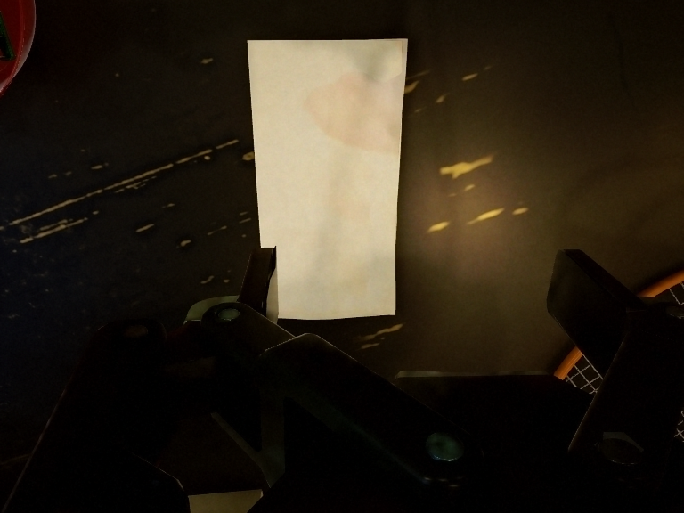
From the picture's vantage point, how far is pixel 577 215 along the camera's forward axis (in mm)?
317

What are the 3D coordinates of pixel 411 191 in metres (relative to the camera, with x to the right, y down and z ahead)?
(0.041, -0.039, 0.307)

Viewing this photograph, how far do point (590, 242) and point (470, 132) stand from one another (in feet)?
0.353

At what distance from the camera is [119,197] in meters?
0.303

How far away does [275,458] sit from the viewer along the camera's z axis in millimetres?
99

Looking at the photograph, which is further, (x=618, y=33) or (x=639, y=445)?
(x=618, y=33)

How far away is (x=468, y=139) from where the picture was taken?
29.6cm

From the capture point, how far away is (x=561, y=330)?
1.146 feet

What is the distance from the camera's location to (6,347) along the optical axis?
339mm

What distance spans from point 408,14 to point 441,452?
9.95 inches

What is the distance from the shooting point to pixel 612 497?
6.8 centimetres

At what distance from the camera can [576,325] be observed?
5.73 inches

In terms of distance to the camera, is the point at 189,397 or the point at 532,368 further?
the point at 532,368

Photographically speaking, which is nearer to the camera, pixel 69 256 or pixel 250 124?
pixel 250 124

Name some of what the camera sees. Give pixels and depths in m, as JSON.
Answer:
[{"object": "white paper", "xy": [310, 101], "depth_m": 0.282}]

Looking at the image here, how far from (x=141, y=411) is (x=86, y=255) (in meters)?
0.243

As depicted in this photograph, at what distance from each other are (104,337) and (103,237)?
0.233 meters

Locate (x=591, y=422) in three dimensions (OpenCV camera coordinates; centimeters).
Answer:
(3.7, 2.5, 7.7)
